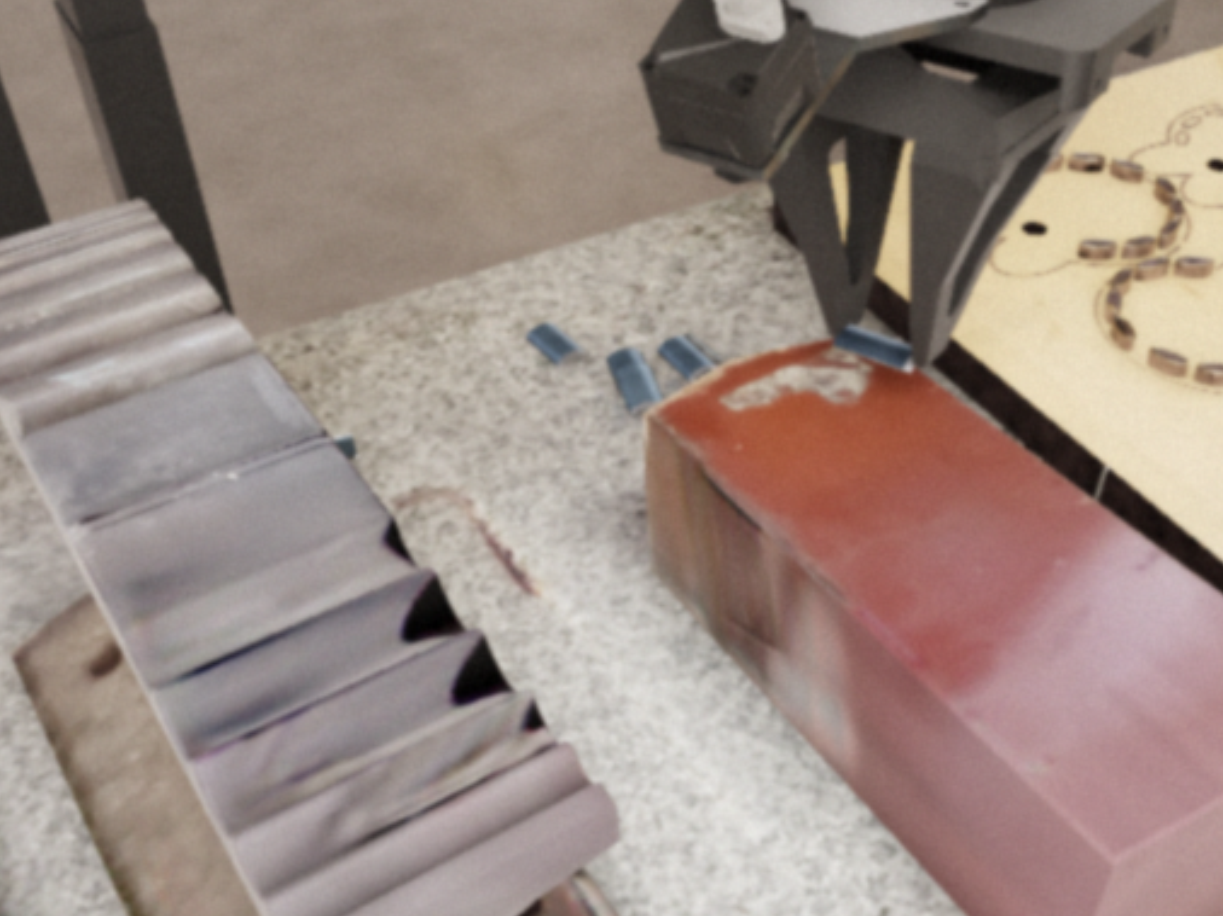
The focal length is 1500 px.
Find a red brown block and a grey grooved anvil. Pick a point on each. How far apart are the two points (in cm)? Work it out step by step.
Red brown block: at (1033, 798), depth ≈ 32.2 cm
Grey grooved anvil: at (317, 905), depth ≈ 24.5 cm
Offset in the image plane ≈ 13.3 cm
Depth offset = 32.2 - 24.5 = 7.7 cm
Straight-line distance = sqrt(offset in the image plane^2 + depth offset^2) = sqrt(13.3^2 + 7.7^2) = 15.4 cm
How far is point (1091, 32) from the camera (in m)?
0.322
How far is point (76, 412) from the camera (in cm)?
34.3
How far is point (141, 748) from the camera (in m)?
0.397
